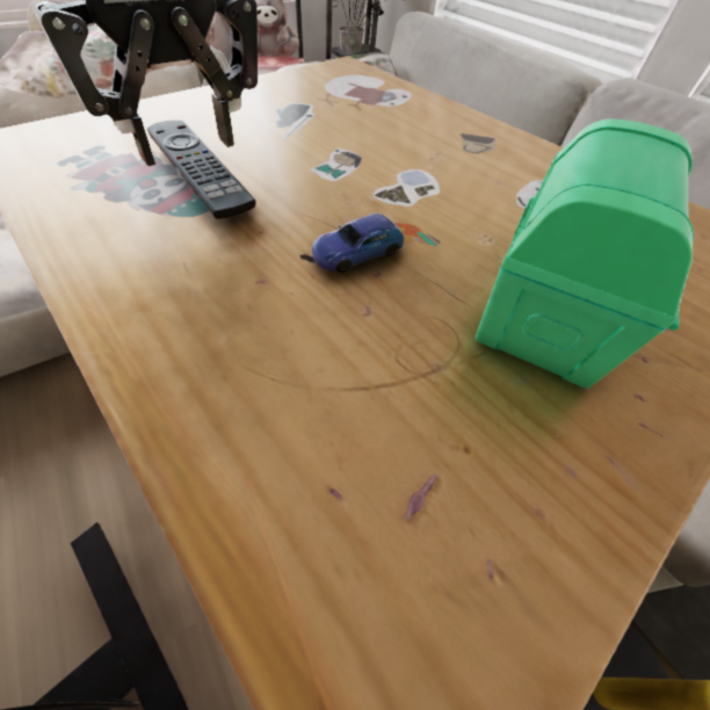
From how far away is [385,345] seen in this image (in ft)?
0.799

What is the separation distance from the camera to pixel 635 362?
25.1 centimetres

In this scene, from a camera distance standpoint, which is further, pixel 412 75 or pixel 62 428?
pixel 412 75

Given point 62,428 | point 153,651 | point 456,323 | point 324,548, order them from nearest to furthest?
point 324,548
point 456,323
point 153,651
point 62,428

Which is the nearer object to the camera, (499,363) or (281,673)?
(281,673)

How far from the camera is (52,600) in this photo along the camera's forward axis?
915mm

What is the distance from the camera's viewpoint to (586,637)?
0.537 feet

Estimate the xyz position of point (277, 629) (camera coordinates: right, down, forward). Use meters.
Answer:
(-0.030, 0.104, 0.155)

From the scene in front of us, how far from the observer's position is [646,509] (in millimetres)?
196

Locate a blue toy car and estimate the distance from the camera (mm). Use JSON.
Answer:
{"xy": [345, 245], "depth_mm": 275}

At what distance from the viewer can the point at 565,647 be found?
161 mm

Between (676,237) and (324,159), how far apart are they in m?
0.306

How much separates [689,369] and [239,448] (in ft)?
0.888

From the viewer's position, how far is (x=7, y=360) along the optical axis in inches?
45.61

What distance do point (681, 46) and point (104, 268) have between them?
1.491 meters

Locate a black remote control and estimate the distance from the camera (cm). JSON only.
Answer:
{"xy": [234, 201], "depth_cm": 30.1}

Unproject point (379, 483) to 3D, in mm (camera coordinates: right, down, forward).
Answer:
(11, 61, 192)

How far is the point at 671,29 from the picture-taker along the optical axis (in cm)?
103.2

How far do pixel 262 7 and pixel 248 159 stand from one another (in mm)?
1629
